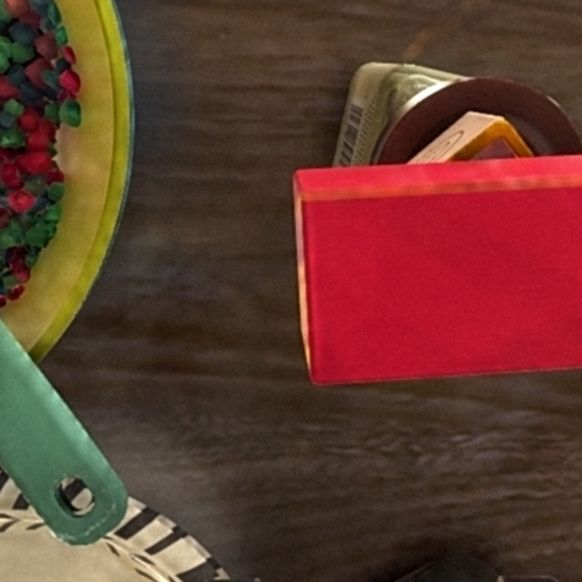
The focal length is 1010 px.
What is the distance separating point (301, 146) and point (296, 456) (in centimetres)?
10.1

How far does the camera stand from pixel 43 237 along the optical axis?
262 mm

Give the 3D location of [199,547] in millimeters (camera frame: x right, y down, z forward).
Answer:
(-27, 76, 300)

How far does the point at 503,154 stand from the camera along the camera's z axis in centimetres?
17.5

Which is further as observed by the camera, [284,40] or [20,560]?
[20,560]

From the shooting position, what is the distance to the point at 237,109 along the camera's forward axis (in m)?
0.30

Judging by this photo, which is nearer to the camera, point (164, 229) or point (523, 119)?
point (523, 119)

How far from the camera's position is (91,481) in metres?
0.23

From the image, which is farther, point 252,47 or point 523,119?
point 252,47

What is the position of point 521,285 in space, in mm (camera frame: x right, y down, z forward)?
(34, -1, 148)

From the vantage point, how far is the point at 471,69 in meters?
0.30

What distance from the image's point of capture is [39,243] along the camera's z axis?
0.26 m

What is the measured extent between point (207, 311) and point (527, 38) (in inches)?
5.11

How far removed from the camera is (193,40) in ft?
0.98

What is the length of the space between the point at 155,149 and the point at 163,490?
11.1 centimetres

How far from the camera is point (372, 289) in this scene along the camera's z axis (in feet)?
0.48

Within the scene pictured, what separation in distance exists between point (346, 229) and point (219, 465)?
199 millimetres
